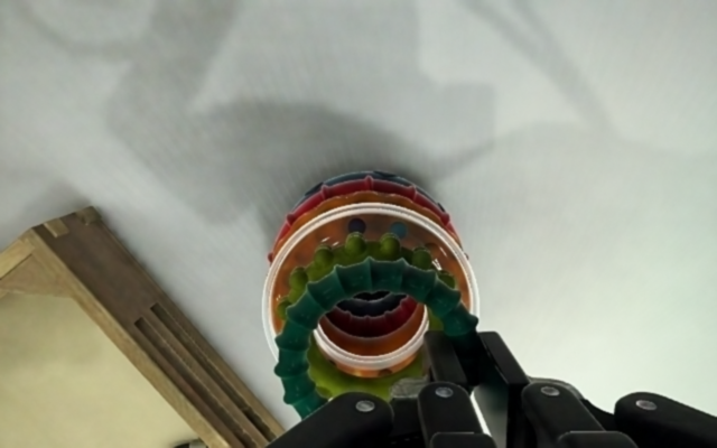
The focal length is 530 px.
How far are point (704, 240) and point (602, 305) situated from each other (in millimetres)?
65

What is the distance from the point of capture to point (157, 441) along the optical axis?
0.32m

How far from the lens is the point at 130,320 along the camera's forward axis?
10.09 inches

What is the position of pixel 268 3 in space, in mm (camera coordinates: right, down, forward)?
(-46, -112, 270)

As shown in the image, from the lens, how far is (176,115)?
0.28 m

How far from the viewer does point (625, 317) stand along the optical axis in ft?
1.00

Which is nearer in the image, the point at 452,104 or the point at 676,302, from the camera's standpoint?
the point at 452,104

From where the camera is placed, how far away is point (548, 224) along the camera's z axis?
0.963 ft

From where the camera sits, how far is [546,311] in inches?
11.96

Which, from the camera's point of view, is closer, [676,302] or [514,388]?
[514,388]

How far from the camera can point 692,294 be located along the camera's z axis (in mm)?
302

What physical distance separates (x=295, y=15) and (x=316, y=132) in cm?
6.0

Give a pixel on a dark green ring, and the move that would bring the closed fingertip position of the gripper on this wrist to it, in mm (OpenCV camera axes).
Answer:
(384, 277), offset (-24, -25, -14)

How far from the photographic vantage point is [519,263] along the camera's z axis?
0.978ft

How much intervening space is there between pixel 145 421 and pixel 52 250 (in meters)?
0.13

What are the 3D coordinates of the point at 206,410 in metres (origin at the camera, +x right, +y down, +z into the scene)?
(-0.075, 0.092, 0.263)

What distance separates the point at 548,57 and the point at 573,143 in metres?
0.05

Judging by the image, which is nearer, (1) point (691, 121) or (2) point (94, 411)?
(1) point (691, 121)
